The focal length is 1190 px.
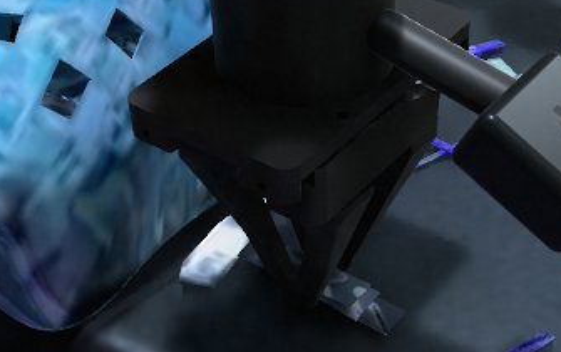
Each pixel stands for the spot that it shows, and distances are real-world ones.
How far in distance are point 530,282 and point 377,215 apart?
6.9 centimetres

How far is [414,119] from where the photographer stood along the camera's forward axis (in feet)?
1.25

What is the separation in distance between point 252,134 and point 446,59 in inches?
2.34

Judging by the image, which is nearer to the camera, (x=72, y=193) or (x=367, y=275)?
(x=72, y=193)

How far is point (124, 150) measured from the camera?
0.41 meters

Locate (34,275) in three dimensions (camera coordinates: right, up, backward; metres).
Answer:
(-0.085, -0.035, -0.410)

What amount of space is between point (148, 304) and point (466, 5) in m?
0.25

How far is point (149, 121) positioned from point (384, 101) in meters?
0.07

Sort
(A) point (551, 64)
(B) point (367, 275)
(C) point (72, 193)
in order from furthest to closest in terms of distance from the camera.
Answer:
(B) point (367, 275) → (C) point (72, 193) → (A) point (551, 64)

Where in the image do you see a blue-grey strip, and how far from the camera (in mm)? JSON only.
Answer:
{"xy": [337, 287], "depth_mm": 428}

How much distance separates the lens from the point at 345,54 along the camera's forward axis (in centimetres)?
34.5

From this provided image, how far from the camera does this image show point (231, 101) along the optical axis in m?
0.36

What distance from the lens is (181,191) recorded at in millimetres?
456

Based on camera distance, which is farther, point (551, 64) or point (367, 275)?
point (367, 275)

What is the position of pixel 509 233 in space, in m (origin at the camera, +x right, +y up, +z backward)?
(0.088, -0.022, -0.458)

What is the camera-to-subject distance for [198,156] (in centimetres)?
38.7

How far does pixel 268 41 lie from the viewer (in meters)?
0.34

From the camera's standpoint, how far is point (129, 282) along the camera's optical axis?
447 mm
